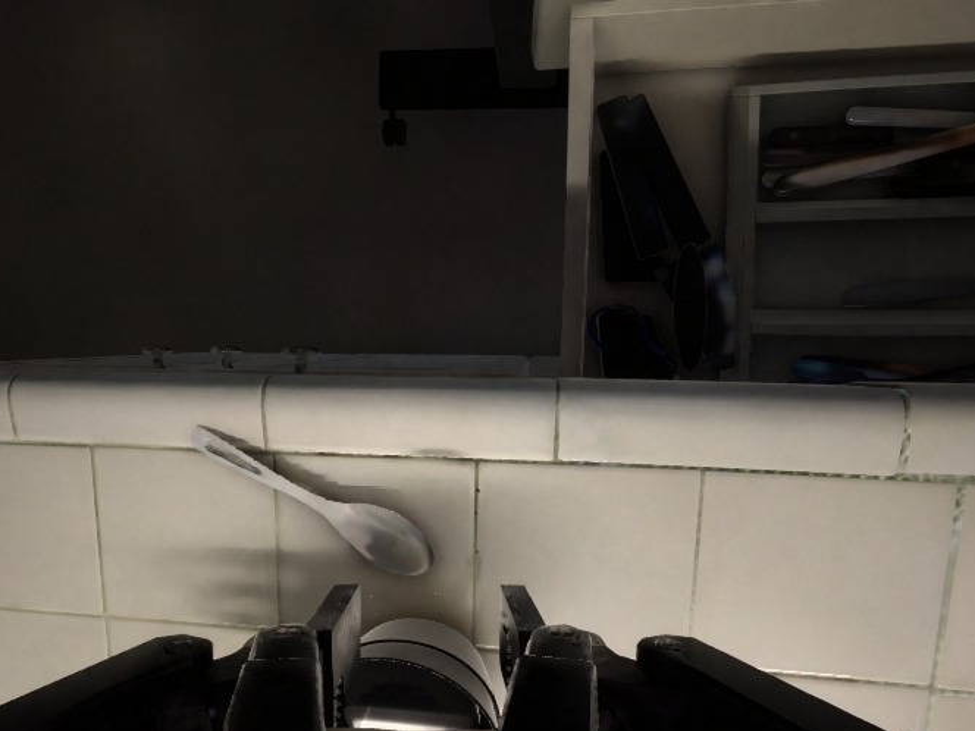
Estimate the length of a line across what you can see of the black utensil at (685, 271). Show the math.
Real size ≈ 20.3 cm
Opposite edges: (612, 98), (727, 368)
Size in pixels = sqrt((727 - 612)^2 + (368 - 98)^2) = 293 px
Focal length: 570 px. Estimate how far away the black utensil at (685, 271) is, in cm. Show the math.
Depth = focal length * real size / size in pixels = 570 * 20.3 / 293 = 39.5 cm
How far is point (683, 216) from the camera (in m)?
0.392
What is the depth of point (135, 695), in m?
0.091
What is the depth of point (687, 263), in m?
0.385
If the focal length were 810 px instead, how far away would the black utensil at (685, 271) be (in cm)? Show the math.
Depth = focal length * real size / size in pixels = 810 * 20.3 / 293 = 56.1 cm
